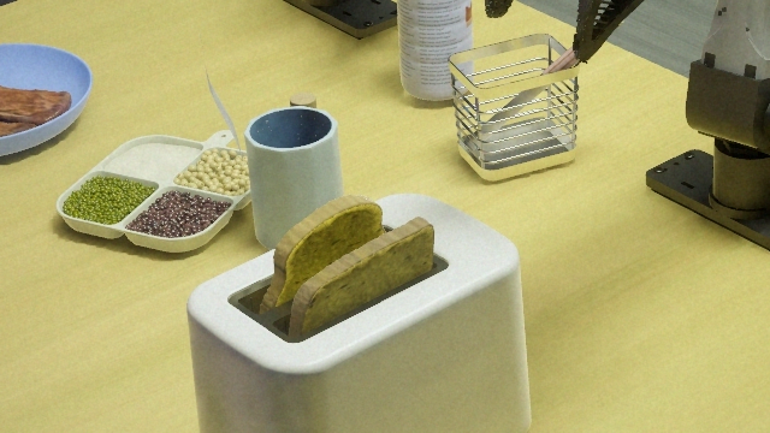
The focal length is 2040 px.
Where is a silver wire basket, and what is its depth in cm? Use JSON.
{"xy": [513, 156], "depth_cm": 187.3}
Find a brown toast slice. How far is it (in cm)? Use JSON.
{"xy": [371, 260], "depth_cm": 141.4}
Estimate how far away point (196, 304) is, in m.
1.435
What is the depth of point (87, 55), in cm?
217.3
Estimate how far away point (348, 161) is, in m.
1.938
